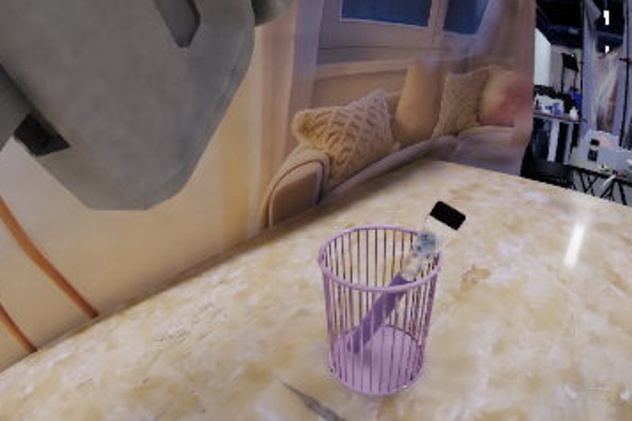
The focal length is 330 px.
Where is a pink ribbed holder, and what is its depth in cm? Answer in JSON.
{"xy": [404, 359], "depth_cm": 24.4}
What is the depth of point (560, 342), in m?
0.243
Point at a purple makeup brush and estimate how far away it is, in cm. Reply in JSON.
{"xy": [443, 229], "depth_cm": 18.9}
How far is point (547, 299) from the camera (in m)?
0.297
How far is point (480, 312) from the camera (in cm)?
29.1
